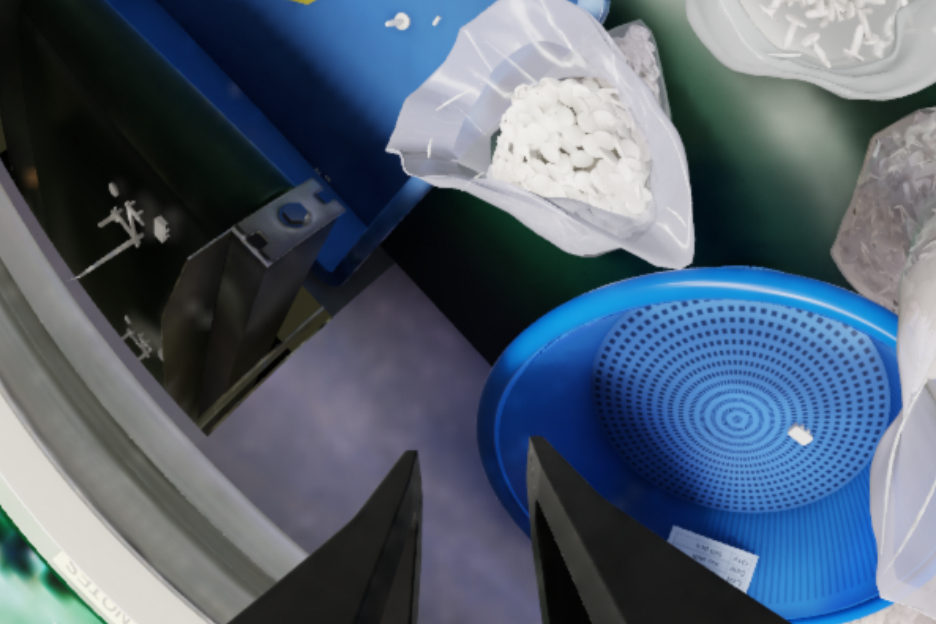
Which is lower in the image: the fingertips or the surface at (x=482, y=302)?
the fingertips
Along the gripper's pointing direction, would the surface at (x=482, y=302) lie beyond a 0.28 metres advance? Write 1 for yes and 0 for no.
1
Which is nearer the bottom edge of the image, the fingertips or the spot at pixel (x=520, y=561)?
the spot at pixel (x=520, y=561)
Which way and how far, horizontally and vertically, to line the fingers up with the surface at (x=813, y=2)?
right by 0.207 metres, then up by 0.167 metres
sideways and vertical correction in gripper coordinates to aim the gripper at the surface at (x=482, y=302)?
right by 0.024 metres, then down by 0.138 metres
